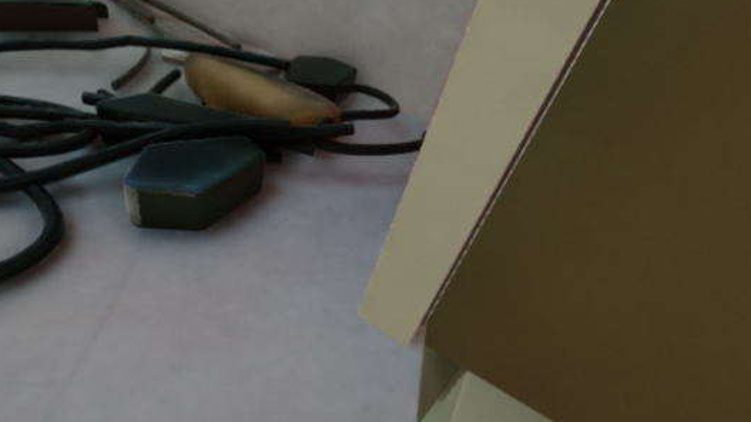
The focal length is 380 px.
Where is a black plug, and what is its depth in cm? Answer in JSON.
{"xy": [213, 171], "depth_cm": 10.5}
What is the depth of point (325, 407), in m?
0.07
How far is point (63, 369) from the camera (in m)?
0.07
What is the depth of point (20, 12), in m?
0.18
